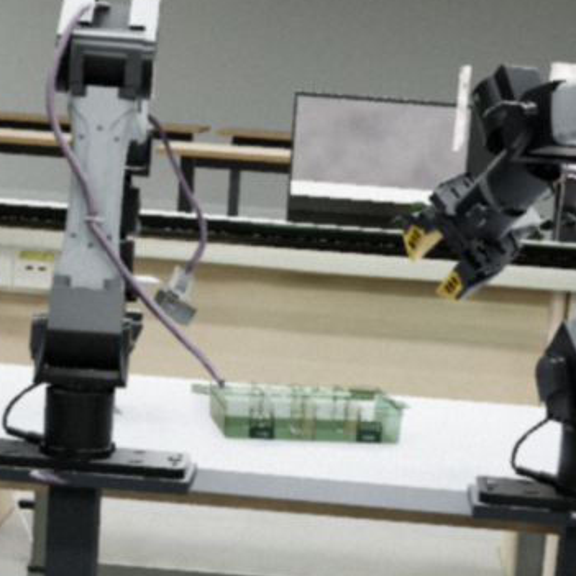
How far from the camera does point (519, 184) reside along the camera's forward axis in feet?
5.399

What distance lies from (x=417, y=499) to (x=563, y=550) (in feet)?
0.554

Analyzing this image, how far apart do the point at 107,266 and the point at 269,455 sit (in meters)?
0.298

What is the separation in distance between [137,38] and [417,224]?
33.7 cm

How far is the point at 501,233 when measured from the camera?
5.586 ft

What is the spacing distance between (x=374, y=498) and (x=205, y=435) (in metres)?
0.242

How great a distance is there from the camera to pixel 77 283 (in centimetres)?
155.3

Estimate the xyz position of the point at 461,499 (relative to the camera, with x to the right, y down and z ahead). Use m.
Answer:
(0.164, 0.200, 1.643)

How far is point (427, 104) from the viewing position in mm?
3766

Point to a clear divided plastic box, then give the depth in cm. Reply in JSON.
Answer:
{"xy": [245, 412], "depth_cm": 179.9}

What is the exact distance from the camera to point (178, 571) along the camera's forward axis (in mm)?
2132

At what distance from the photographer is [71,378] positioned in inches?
60.33

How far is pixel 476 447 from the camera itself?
185.9cm

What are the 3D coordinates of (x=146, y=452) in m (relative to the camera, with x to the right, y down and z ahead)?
(-0.128, 0.149, 1.581)

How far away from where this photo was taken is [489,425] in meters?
1.988
